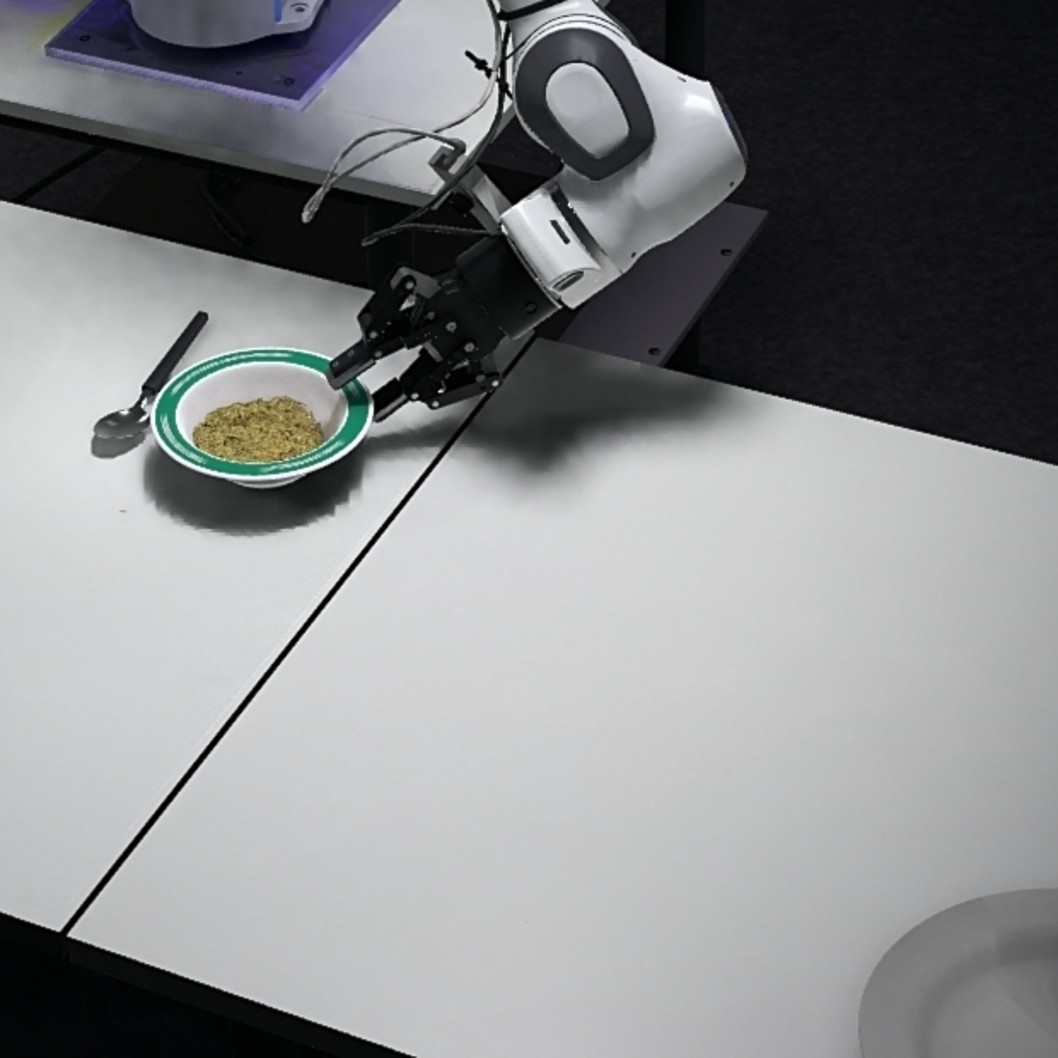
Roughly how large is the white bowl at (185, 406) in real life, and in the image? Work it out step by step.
Actual size ≈ 16.7 cm
Edges: (150, 418), (371, 418)
Size in the image = 371 - 150 = 221 px
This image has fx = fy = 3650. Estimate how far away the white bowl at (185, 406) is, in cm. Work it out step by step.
Depth = focal length × actual size / size in the image = 3650 × 16.7 / 221 = 275.8 cm
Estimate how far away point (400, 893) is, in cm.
239.0
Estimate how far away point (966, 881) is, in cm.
235.9
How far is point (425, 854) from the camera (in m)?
2.42
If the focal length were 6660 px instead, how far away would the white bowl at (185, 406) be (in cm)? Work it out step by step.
Depth = focal length × actual size / size in the image = 6660 × 16.7 / 221 = 503.3 cm
